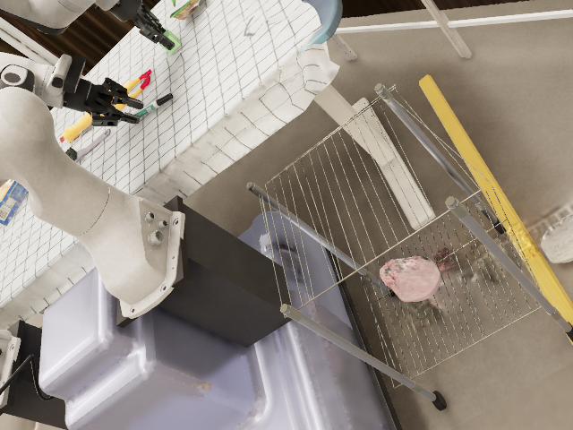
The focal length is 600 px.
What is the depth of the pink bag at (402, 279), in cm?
147.5
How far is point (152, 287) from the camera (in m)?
1.04
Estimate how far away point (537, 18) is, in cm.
157.7
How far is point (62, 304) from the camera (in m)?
1.21
